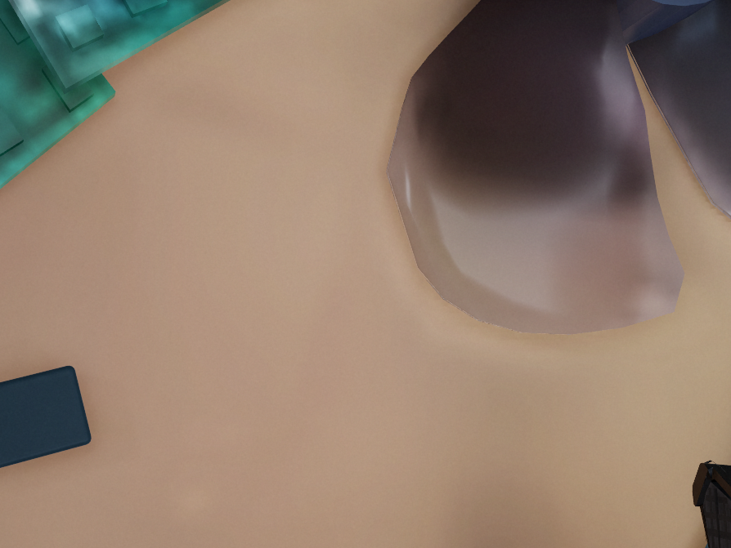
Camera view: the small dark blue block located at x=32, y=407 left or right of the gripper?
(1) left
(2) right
(1)
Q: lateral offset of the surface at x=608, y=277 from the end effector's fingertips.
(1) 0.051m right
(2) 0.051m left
(1)
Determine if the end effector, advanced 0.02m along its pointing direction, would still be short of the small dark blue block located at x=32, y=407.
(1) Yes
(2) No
(1)
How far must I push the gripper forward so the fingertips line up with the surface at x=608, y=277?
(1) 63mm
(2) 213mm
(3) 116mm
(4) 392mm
(1)
